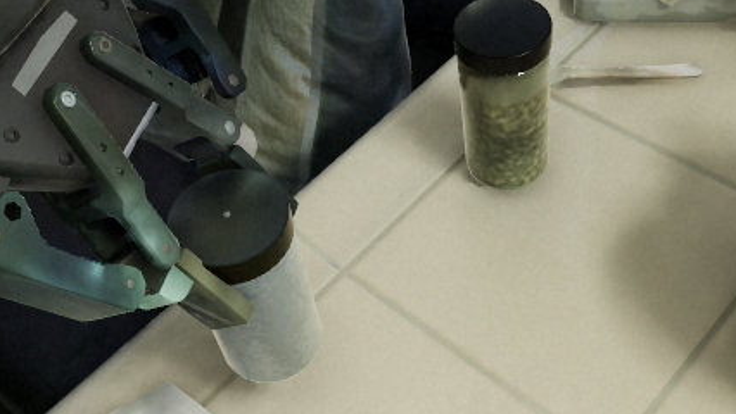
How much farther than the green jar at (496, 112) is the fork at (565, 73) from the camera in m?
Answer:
0.070 metres
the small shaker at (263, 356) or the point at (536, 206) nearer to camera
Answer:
The small shaker at (263, 356)
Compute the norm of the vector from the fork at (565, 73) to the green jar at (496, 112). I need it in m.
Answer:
0.089 metres
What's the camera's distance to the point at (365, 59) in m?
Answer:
0.812 metres
